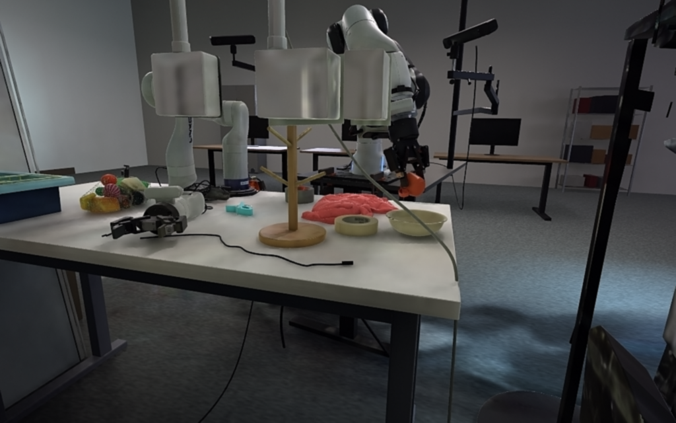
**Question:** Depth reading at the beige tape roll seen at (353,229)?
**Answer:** 86.6 centimetres from the camera.

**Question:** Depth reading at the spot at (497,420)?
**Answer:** It's 127.6 centimetres away.

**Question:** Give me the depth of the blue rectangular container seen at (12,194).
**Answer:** Looks like 93.2 centimetres.

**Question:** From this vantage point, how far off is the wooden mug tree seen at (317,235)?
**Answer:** About 81.4 centimetres.

